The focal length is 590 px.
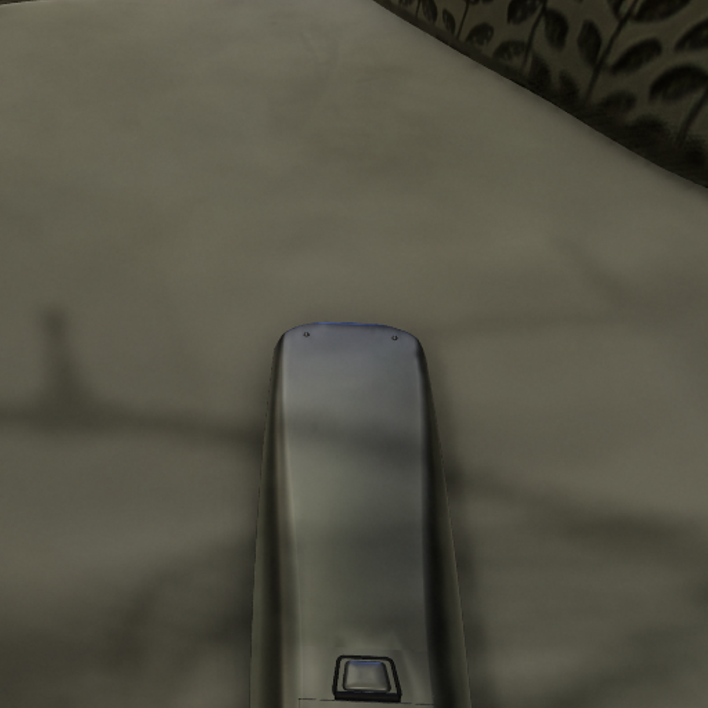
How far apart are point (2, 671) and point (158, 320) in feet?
0.35

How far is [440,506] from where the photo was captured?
14.5cm

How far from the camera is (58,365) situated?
0.18 m

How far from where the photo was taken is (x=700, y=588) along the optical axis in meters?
0.16

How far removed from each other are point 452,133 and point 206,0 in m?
0.23

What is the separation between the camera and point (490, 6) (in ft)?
0.99

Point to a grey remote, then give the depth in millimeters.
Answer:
(389,634), 121 millimeters

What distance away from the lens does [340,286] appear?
212mm

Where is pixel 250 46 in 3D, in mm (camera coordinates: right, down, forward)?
(-62, -178, 332)

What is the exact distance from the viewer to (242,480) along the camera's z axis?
0.16 meters

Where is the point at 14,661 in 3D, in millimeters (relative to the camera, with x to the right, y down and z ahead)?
(-77, 69, 128)

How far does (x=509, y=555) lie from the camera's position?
15.5 cm

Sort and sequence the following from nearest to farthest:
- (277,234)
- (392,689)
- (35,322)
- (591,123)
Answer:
(392,689) → (35,322) → (277,234) → (591,123)

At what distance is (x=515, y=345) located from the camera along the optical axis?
0.658 ft

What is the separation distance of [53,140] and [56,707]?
22.5 cm

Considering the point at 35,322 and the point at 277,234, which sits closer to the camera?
the point at 35,322

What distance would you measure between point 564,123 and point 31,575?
11.01 inches

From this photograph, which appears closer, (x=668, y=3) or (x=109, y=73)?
(x=668, y=3)
